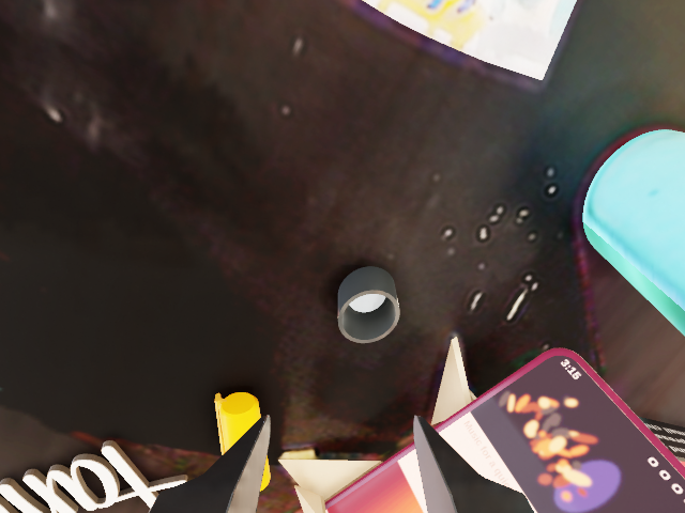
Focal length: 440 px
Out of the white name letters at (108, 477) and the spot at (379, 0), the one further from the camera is the white name letters at (108, 477).
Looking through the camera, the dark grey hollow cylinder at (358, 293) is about 16 centimetres away.
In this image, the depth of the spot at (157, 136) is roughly 14 centimetres.
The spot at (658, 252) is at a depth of 14 centimetres.
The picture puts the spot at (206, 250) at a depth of 16 centimetres.
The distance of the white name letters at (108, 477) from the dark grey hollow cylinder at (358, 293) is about 14 centimetres.
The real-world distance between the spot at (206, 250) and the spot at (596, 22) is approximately 16 centimetres.
